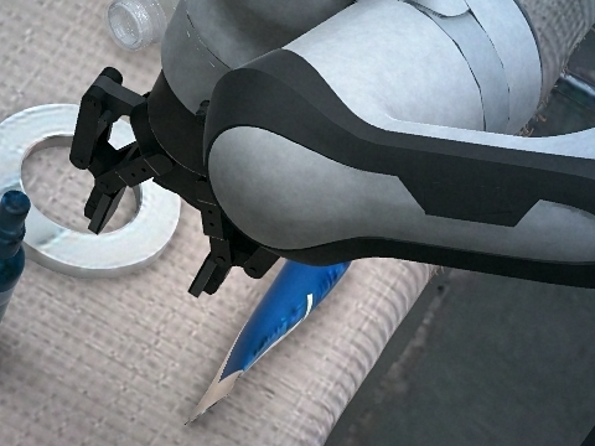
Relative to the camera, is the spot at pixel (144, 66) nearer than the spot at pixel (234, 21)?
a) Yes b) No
b)
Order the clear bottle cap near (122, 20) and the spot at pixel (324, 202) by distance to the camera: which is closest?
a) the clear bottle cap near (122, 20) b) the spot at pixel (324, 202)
b)
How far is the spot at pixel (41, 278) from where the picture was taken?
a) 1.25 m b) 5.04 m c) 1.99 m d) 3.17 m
c)
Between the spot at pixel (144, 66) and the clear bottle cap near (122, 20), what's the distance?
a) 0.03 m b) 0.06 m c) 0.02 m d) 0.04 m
d)
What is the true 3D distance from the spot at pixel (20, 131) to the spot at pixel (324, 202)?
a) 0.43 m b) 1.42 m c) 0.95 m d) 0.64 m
d)
